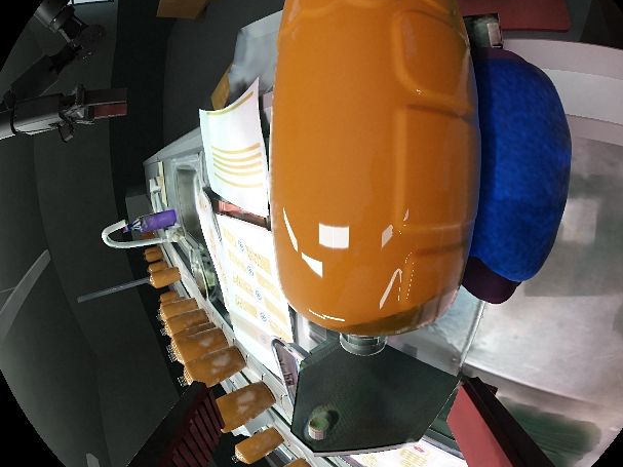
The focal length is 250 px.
Operator: Do we move right or left to line up with the white patterned sheet at (247,326)?
[A] right
[B] left
Robot: B
Operator: Between the gold stripe sheet at (226,152) and point (267,139), which lies closer to the gripper fingers?
[A] point (267,139)
[B] the gold stripe sheet at (226,152)
Robot: A
Operator: What's the distance between the gripper's fingertips and point (216,129)?
[A] 16 in
[B] 10 in
Robot: A
Operator: How much should the hand move up or down, in its own frame, to line up with point (475,63)?
[A] 5 in down
[B] 5 in up
Robot: B
Operator: Does reaching point (475,63) mean moving the hand left or right?
[A] right
[B] left
Robot: A
Operator: Find the distance between the white patterned sheet at (247,326) and the camera.
[A] 12 in
[B] 18 in
[C] 38 in
[D] 26 in
Robot: B
